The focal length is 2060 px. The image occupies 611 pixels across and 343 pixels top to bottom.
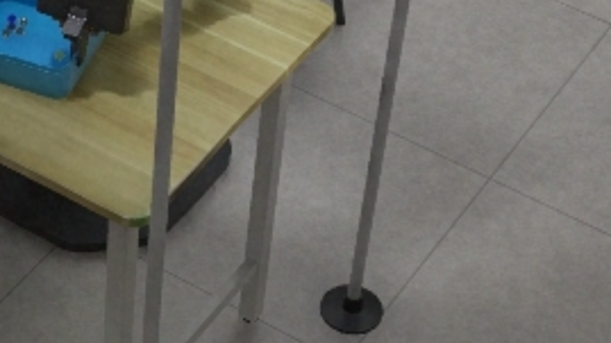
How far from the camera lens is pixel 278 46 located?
3.321m

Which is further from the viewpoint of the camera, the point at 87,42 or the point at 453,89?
the point at 453,89

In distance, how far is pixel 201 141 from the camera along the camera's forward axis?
123.87 inches

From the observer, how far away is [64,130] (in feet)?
10.287

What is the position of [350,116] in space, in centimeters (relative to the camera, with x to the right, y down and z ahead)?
(9.5, -11.4, 431.2)

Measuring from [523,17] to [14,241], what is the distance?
131.0cm

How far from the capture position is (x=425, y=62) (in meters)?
4.458

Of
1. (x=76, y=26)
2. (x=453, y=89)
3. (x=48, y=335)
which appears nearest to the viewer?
(x=76, y=26)

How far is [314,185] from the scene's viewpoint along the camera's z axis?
163.71 inches

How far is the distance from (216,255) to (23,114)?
0.917m

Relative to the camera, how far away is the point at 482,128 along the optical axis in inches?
170.32

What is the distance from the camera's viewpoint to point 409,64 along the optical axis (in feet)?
14.593

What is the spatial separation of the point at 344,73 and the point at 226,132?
126.6cm

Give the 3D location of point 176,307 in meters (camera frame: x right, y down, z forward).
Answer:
(-0.244, 0.256, 3.889)

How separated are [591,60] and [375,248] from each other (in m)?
0.779

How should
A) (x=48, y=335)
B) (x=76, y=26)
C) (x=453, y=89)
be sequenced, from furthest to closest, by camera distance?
(x=453, y=89)
(x=48, y=335)
(x=76, y=26)

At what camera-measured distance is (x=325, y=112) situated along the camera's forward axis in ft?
14.157

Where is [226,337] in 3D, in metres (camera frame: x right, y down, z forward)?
(-0.148, 0.308, 3.849)

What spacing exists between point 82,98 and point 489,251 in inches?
45.77

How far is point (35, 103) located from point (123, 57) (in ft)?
0.579

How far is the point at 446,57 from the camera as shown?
14.683 ft

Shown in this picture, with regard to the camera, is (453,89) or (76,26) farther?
(453,89)
